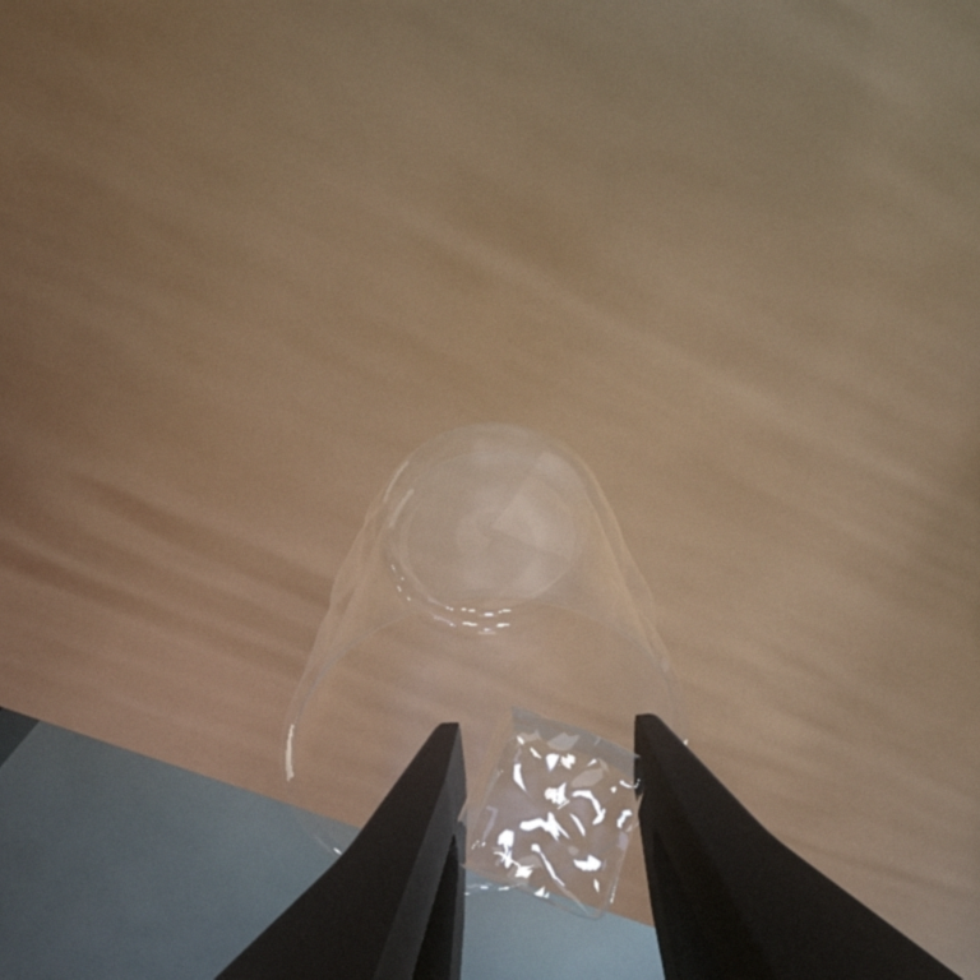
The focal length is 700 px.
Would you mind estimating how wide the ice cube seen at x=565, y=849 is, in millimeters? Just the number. 22
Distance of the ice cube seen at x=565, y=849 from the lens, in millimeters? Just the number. 90
